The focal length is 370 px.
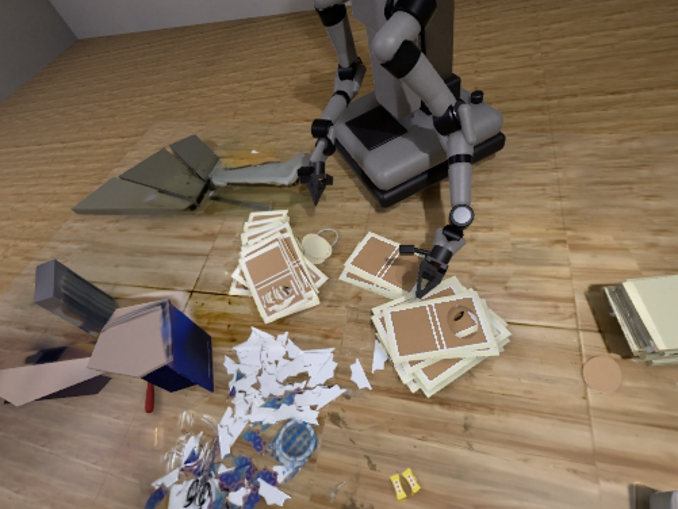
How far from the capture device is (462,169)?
103.5 cm

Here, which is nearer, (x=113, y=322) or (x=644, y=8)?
(x=113, y=322)

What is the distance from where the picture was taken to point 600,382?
0.91m

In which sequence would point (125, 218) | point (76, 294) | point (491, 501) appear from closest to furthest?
point (491, 501), point (76, 294), point (125, 218)

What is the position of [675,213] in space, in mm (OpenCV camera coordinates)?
(951, -116, 1116)

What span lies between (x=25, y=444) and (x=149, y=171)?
4.051 feet

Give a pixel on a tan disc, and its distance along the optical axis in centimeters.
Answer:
(605, 372), 91.5 centimeters

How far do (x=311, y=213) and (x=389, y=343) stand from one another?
627mm

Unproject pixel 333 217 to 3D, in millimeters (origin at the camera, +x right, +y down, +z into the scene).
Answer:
(-25, -140, 1395)

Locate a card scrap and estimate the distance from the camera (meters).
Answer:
(274,389), 1.054 meters

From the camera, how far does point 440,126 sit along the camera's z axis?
1.05 meters

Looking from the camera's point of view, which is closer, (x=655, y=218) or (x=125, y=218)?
(x=655, y=218)

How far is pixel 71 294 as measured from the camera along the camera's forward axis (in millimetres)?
1155

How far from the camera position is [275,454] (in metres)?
0.95

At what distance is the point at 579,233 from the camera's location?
3.747ft

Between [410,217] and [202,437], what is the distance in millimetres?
964

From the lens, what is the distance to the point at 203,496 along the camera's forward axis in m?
0.93

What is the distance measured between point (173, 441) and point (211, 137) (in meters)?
1.48

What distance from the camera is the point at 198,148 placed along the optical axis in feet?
5.88
